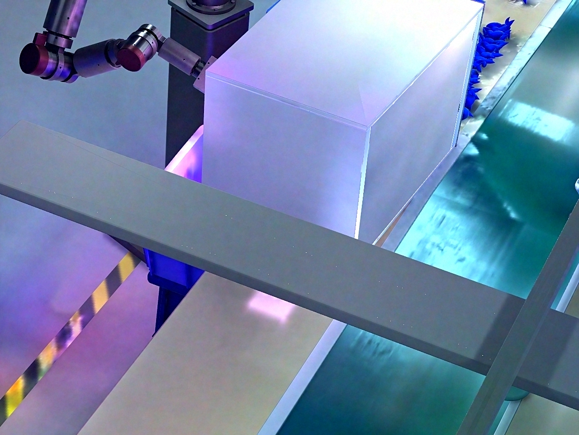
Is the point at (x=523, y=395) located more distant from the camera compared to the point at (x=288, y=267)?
yes
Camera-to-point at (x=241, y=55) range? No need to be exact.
about 11 feet
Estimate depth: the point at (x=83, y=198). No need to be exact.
about 8 feet
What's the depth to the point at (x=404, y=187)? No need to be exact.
about 12 feet
